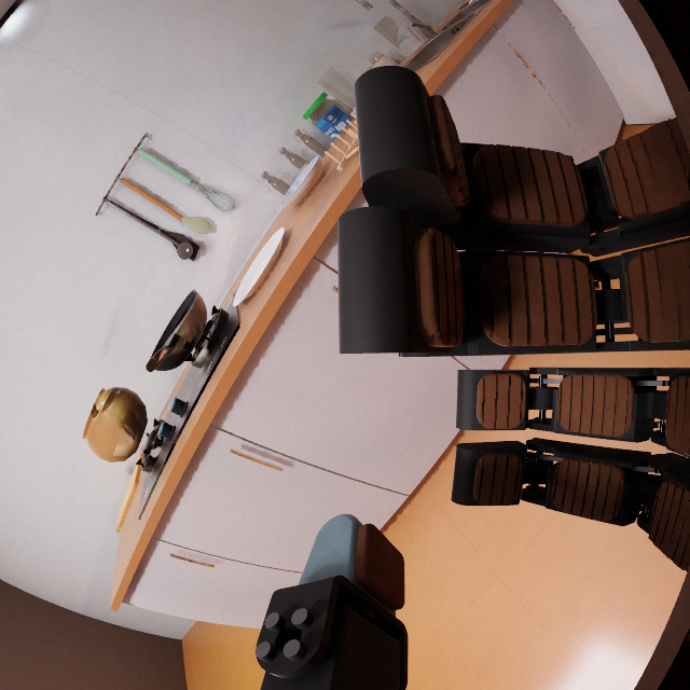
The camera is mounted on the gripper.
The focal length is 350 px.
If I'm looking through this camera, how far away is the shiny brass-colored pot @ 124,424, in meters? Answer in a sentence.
The z-distance from the camera to the shiny brass-colored pot @ 124,424 is 0.891 m.
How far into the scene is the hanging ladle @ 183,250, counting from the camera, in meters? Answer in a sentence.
The z-distance from the camera to the hanging ladle @ 183,250 is 1.215 m.
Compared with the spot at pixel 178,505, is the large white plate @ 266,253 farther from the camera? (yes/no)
Yes.
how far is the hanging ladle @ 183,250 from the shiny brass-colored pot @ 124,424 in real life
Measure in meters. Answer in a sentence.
The distance from the shiny brass-colored pot @ 124,424 to the hanging ladle @ 183,250 is 0.690 m.
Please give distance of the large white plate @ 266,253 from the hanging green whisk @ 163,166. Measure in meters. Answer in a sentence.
The direct distance between the large white plate @ 266,253 and the hanging green whisk @ 163,166 works out to 0.611 m.
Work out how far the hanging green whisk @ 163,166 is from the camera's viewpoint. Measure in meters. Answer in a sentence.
The z-distance from the camera to the hanging green whisk @ 163,166 is 1.065 m.
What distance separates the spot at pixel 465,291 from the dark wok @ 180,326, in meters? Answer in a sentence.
The real-world distance between the spot at pixel 465,291 and the dark wok @ 180,326 is approximately 0.915 m.
